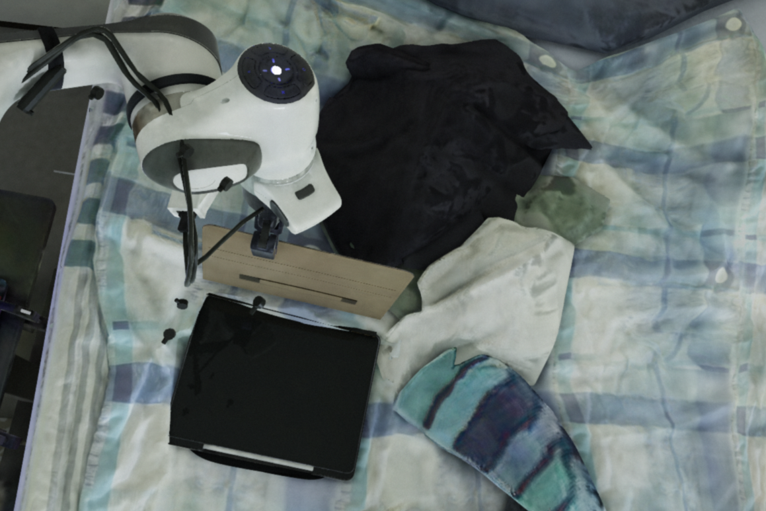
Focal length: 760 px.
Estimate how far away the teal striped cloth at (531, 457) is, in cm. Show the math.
Real size ≈ 13.6 cm
Endpoints: (506, 492), (559, 421)
Apparent size = √((559 − 506)² + (492 − 421)²) = 89 px
Distance from the camera = focal length × real size ÷ apparent size = 760 × 13.6 ÷ 89 = 116.1 cm
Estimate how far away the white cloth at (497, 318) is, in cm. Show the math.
Real size ≈ 22.3 cm
Endpoints: (421, 298), (557, 334)
Apparent size = √((557 − 421)² + (334 − 298)²) = 141 px
Distance from the camera = focal length × real size ÷ apparent size = 760 × 22.3 ÷ 141 = 120.2 cm
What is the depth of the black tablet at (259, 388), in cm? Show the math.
Real size ≈ 28.5 cm
Endpoints: (179, 370), (366, 413)
Apparent size = √((366 − 179)² + (413 − 370)²) = 192 px
Distance from the camera = focal length × real size ÷ apparent size = 760 × 28.5 ÷ 192 = 112.8 cm
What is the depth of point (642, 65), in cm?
140.4
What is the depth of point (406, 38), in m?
1.347
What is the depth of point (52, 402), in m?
1.076
